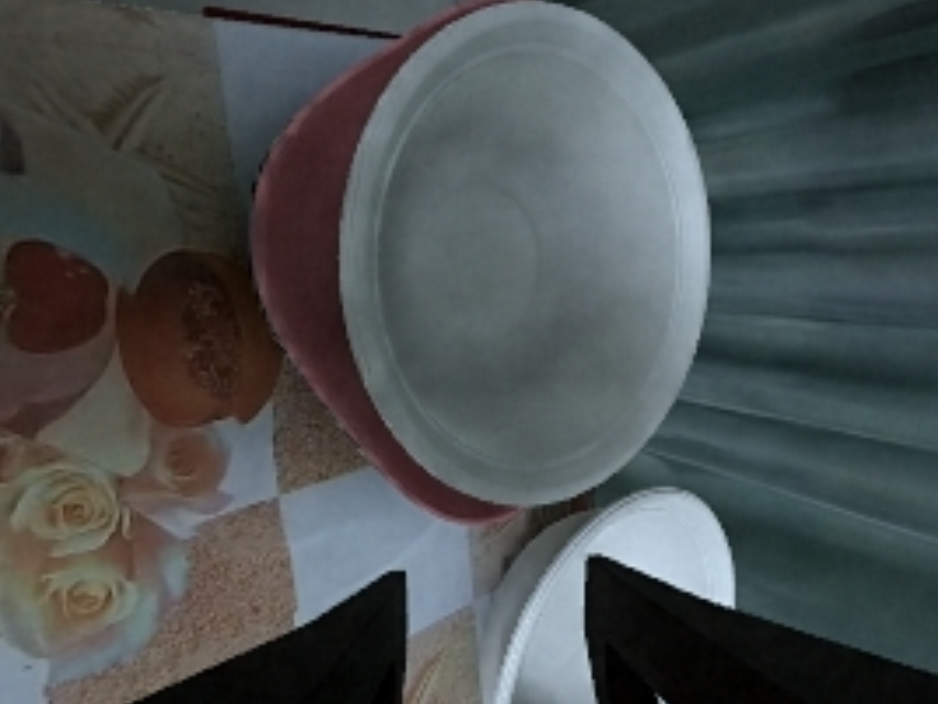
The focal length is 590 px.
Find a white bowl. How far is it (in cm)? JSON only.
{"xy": [463, 313], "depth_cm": 19.5}
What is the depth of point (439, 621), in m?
0.22
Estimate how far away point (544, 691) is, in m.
0.26
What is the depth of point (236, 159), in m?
0.17
